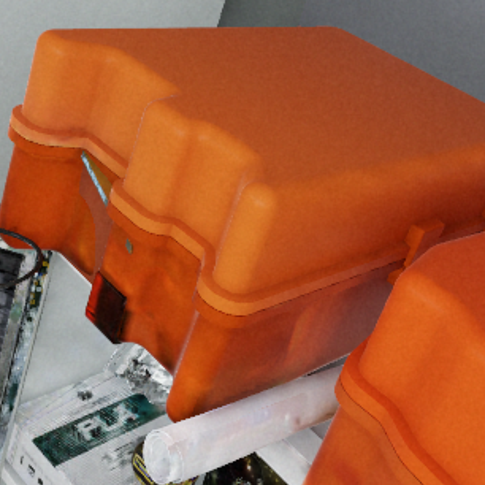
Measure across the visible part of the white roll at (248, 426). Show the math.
True size: about 4.1 cm
Endpoints: (239, 401), (256, 449)
Size in pixels = sqrt((256 - 239)^2 + (449 - 401)^2) = 51 px
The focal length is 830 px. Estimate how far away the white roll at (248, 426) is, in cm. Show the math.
Depth = focal length * true size / size in pixels = 830 * 4.1 / 51 = 66.7 cm
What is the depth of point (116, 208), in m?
0.75
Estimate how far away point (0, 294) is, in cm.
101.6
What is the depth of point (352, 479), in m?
0.62
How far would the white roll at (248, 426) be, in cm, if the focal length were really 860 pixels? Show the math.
Depth = focal length * true size / size in pixels = 860 * 4.1 / 51 = 69.1 cm
